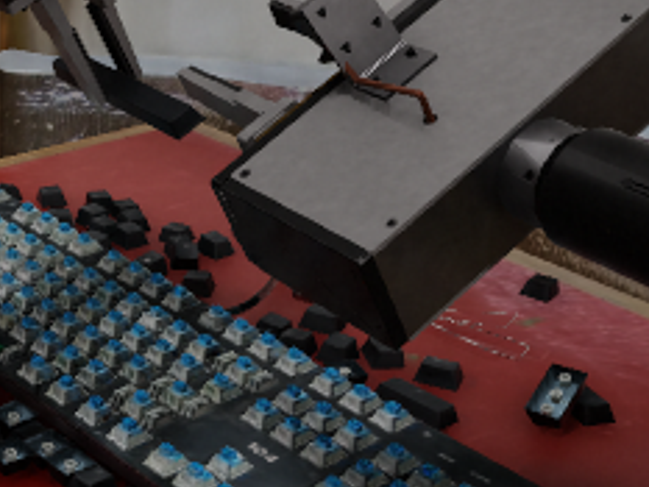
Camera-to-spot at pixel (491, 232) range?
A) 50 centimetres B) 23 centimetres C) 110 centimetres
A
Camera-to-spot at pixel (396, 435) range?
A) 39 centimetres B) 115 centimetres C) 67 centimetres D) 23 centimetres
C
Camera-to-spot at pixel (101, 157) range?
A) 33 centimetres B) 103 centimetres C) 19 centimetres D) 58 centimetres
B
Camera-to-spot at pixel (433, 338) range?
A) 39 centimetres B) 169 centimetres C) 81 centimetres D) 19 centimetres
C
